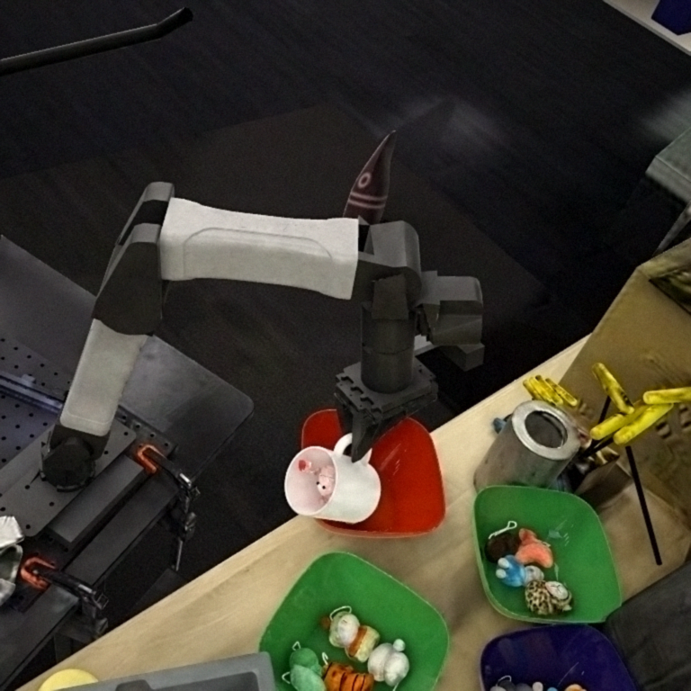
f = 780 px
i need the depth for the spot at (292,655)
92.4 cm
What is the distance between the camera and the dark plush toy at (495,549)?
108.8 cm
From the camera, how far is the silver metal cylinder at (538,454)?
106.4 cm
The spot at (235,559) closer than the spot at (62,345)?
Yes
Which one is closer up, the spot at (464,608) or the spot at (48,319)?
The spot at (464,608)
